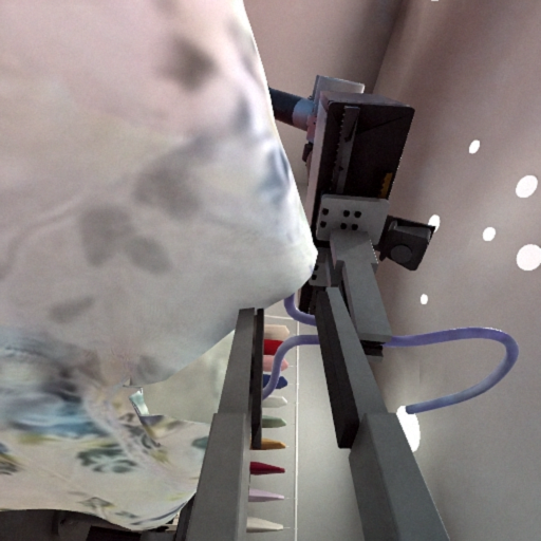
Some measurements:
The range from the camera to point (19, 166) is 2.5 in.
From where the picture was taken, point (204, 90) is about 2.3 in away.
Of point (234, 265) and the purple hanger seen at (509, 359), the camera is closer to point (234, 265).
